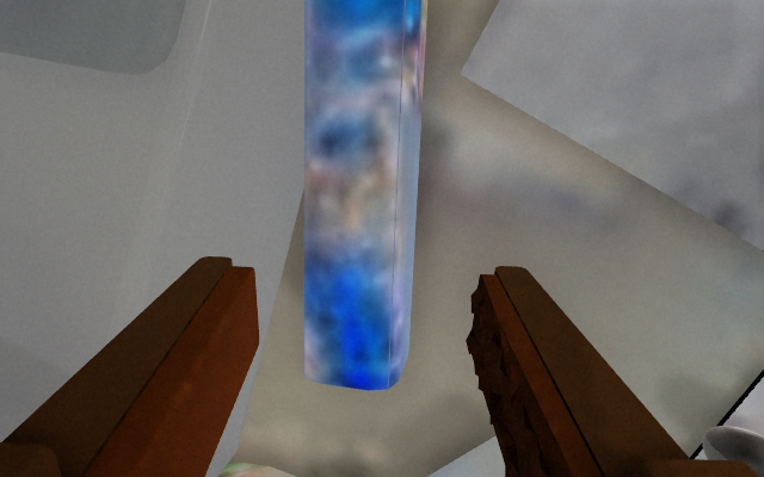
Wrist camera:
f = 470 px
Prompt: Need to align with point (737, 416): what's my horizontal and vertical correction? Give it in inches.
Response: right by 3.1 inches, then down by 1.5 inches

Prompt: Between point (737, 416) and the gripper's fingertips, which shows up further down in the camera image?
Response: point (737, 416)

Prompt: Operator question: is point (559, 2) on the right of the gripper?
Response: yes

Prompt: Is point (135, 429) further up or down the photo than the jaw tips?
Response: down

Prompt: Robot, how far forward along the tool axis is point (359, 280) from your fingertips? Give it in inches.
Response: 0.8 inches

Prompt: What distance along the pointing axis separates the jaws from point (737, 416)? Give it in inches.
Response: 0.8 inches

